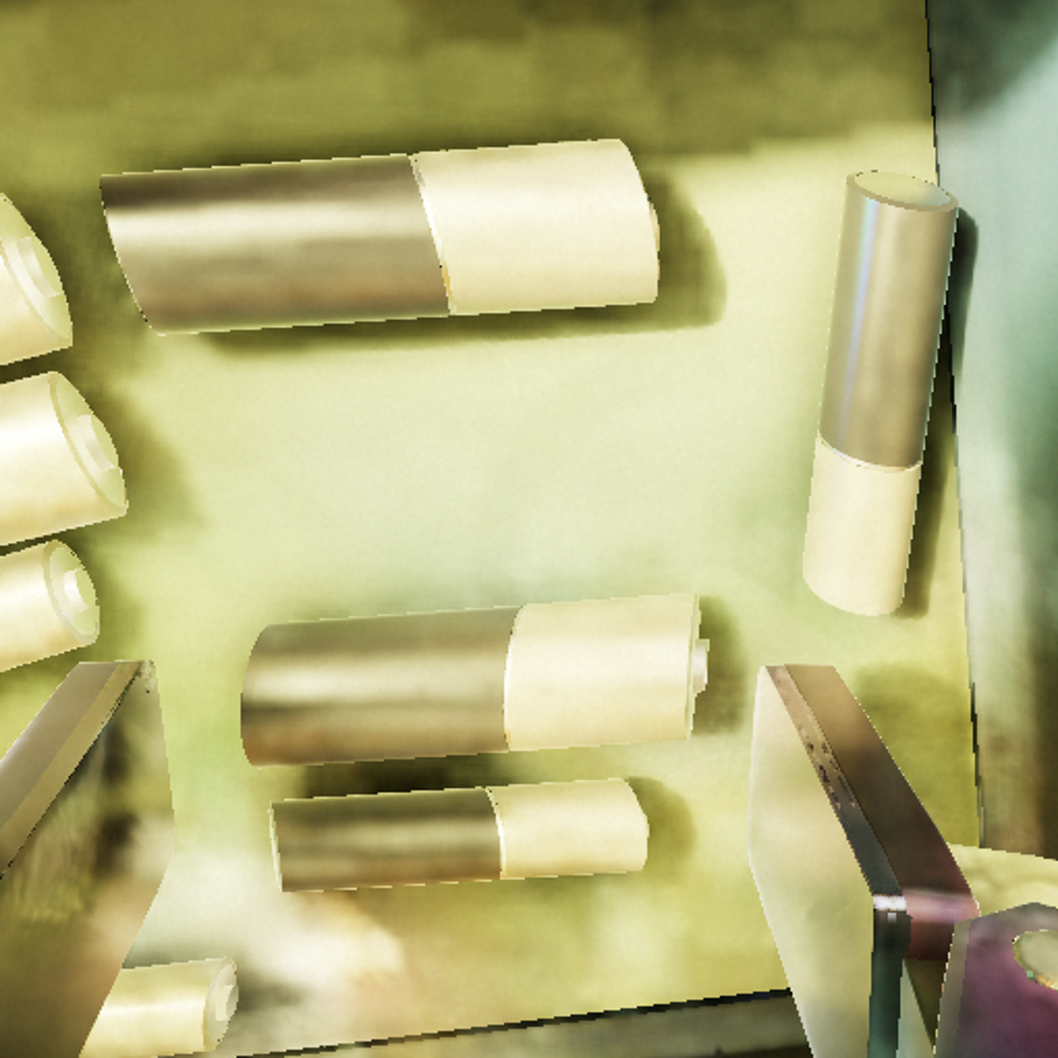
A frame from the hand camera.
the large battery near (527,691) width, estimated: 1.5 centimeters
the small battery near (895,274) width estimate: 1.0 centimeters
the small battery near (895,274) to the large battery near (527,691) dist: 5.4 centimeters
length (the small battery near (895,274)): 4.3 centimeters
